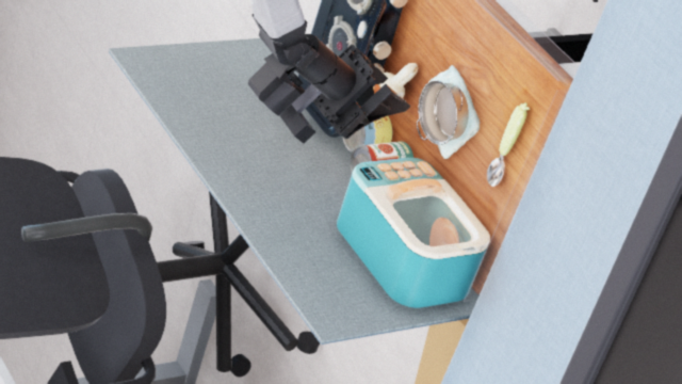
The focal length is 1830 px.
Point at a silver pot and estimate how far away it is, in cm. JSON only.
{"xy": [434, 100], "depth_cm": 286.4}
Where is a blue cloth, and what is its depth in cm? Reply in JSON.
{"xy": [444, 149], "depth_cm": 286.4}
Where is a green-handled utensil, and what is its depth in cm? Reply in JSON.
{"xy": [508, 136], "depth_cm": 271.3}
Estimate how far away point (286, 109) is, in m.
2.691
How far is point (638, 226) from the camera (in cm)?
165.0
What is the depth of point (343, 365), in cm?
445.8
